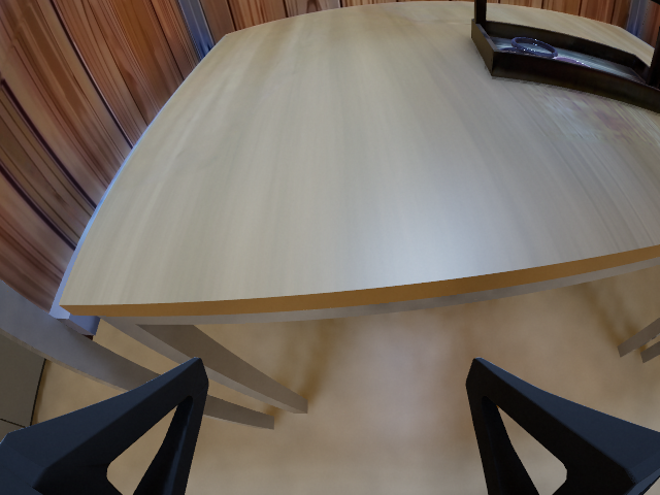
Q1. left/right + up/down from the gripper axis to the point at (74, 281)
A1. left: 229 mm; down: 23 mm

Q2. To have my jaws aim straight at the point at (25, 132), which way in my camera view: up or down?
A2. up

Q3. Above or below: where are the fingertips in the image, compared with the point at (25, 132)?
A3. below

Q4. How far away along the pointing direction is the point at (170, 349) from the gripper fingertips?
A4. 157 mm

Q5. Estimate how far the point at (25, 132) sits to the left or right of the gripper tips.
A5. left: 349 mm

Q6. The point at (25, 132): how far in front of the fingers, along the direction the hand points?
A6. 161 mm

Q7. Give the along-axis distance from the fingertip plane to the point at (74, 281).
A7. 100 mm

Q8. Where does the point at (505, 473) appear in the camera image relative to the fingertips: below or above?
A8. below

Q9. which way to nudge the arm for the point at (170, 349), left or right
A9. left

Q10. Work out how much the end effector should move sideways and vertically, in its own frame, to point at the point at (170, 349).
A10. left: 181 mm; down: 134 mm

